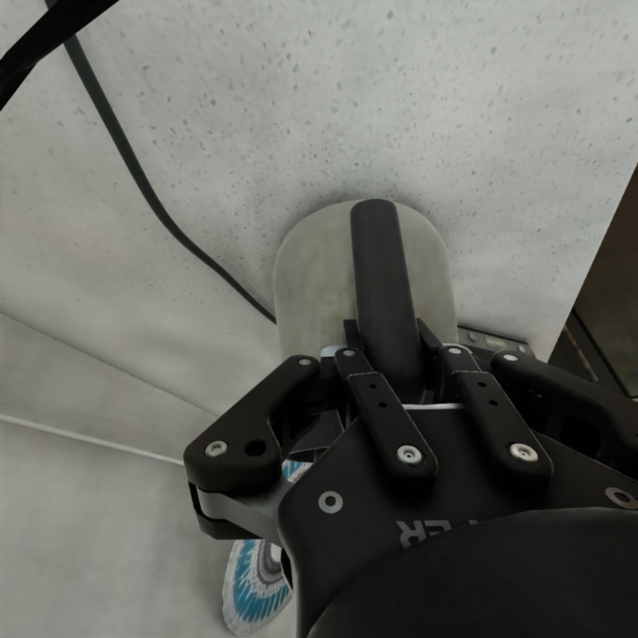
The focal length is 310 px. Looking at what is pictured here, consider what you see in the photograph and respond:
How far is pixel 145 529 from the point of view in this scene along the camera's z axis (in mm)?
485

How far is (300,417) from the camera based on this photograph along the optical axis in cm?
12.2

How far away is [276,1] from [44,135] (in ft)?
0.572

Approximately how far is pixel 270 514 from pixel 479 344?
1.284ft

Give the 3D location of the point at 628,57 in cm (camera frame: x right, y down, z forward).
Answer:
(18.3, -15.4, 18.2)

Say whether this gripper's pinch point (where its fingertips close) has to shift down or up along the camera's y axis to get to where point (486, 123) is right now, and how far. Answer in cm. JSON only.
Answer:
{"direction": "up", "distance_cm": 14.2}

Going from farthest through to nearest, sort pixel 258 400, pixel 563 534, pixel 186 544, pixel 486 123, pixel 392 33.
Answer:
pixel 186 544 > pixel 486 123 > pixel 392 33 > pixel 258 400 > pixel 563 534

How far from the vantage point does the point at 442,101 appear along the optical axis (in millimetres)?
198

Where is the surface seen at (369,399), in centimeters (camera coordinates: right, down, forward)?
(1.4, 2.3, 8.8)

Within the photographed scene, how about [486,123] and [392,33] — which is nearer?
[392,33]

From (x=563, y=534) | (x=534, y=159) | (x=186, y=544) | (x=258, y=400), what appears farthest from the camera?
(x=186, y=544)

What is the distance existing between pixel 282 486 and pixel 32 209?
1.032 feet

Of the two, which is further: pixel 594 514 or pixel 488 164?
pixel 488 164

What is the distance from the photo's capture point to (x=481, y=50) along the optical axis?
0.583 ft

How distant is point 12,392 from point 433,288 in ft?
1.521

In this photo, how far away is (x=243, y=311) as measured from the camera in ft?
1.221

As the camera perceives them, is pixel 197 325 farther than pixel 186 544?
No

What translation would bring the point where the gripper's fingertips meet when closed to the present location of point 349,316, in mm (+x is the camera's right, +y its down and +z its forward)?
(-15, -11, 21)

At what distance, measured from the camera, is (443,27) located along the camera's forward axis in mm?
169

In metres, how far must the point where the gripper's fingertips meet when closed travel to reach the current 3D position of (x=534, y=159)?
0.191

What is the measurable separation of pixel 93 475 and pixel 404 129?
21.98 inches

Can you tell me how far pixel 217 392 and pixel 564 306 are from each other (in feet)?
1.783

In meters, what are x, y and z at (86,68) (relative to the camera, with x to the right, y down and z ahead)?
(-0.111, -0.120, 0.147)

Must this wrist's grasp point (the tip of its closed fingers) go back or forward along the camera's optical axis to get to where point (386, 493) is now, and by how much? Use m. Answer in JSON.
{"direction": "back", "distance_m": 0.102}

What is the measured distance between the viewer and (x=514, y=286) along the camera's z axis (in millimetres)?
348

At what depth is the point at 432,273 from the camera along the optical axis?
0.697 ft

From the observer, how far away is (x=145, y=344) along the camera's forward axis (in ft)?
1.396
